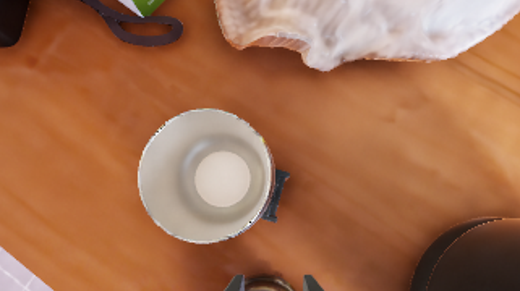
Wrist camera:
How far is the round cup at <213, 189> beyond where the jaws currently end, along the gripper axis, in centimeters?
9.1 centimeters

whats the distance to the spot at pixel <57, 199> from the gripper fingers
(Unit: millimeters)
194 millimeters

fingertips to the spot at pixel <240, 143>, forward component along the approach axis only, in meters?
0.102 meters

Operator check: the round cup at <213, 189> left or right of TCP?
left

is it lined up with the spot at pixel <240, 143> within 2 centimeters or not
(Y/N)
N

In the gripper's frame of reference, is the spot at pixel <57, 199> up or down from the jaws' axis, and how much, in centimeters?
1.7 centimeters down

